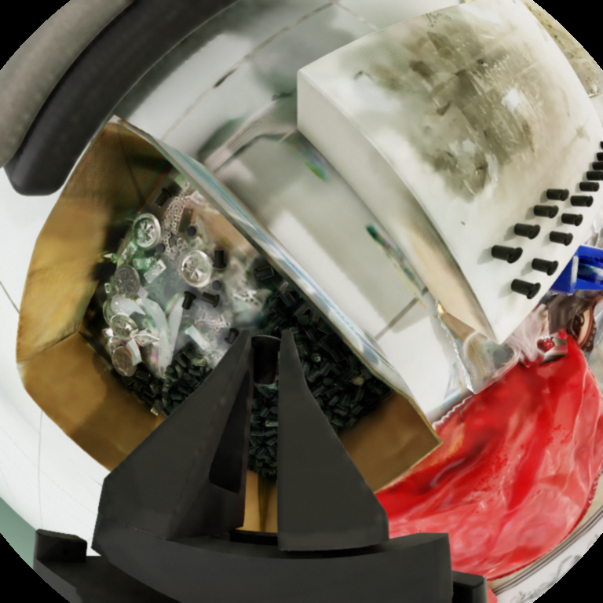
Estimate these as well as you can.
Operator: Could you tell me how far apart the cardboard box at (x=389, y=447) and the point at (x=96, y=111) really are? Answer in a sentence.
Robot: Measured point to point, the cardboard box at (x=389, y=447) and the point at (x=96, y=111) are 39.5 centimeters apart.
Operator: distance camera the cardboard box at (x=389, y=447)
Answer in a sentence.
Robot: From where the picture was taken, the cardboard box at (x=389, y=447) is about 21.2 centimeters away.
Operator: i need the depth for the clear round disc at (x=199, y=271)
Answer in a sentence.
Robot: From the look of it, the clear round disc at (x=199, y=271) is 23.6 centimeters from the camera.
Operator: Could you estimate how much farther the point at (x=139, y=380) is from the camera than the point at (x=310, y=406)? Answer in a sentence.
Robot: The distance from the camera to the point at (x=139, y=380) exceeds that to the point at (x=310, y=406) by 20.0 centimeters.
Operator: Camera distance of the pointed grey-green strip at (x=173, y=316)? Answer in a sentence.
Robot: The estimated depth of the pointed grey-green strip at (x=173, y=316) from the camera is 24.9 centimeters.
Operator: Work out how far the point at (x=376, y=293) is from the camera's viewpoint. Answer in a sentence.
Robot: In this image, the depth of the point at (x=376, y=293) is roughly 25.3 centimeters.
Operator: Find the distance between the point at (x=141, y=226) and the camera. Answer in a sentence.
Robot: Relative to the camera, the point at (x=141, y=226) sits at a depth of 22.1 centimeters.
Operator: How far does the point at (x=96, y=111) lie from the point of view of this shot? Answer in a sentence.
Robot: Along the camera's viewing axis, the point at (x=96, y=111) is 12.4 centimeters out.
